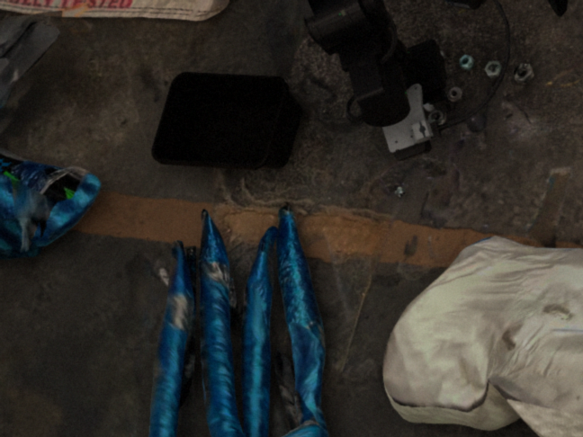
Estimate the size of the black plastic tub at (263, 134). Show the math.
Actual size ~ 17.5 cm
Edge pixels: (160, 117), (298, 124)
Size in the image = sqrt((298 - 160)**2 + (124 - 117)**2) = 138 px
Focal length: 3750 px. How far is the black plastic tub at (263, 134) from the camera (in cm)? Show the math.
Depth = focal length * actual size / size in the image = 3750 * 17.5 / 138 = 475.5 cm
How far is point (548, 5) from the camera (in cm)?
450.2
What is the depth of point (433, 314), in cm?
425.3
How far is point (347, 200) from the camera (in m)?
4.513
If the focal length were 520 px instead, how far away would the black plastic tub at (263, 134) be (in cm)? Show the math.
Depth = focal length * actual size / size in the image = 520 * 17.5 / 138 = 65.9 cm
